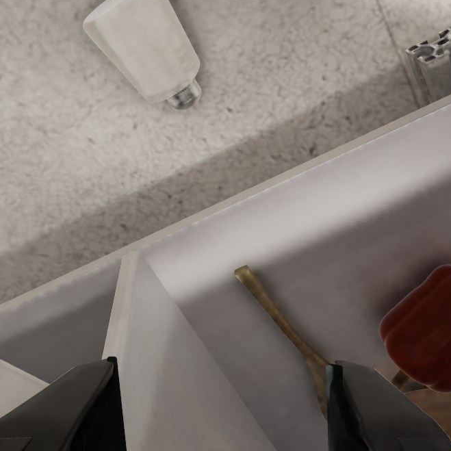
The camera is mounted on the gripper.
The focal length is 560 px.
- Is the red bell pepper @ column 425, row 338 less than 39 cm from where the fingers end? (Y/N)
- Y.
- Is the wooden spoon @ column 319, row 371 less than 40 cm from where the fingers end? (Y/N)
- Y.
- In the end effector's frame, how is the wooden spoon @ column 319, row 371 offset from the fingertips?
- 4.0 cm to the right, 6.4 cm down, 19.1 cm forward.
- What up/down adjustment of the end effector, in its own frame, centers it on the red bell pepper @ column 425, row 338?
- 2.7 cm down.
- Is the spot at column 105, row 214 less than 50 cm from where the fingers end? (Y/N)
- Y.
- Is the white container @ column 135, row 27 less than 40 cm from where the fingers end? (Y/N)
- Y.
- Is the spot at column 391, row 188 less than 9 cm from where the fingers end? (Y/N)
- N.
